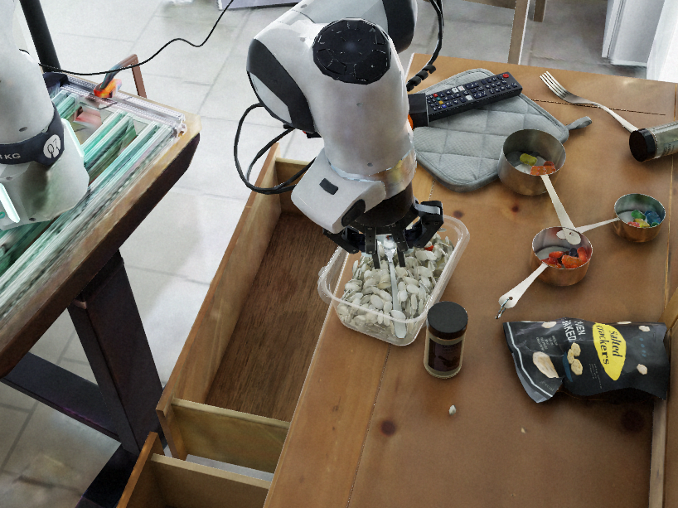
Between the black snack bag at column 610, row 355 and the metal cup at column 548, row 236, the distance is twenty-one centimetres.
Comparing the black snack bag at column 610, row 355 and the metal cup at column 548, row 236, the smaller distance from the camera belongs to the black snack bag.
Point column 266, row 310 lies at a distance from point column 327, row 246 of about sixteen centimetres.
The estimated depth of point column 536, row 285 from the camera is one hundred sixteen centimetres.
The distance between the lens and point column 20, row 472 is one hundred ninety-six centimetres.
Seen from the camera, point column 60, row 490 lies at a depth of one hundred ninety-three centimetres.
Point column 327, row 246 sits one hundred fifty-five centimetres from the camera.
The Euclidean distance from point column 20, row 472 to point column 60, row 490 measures eleven centimetres.
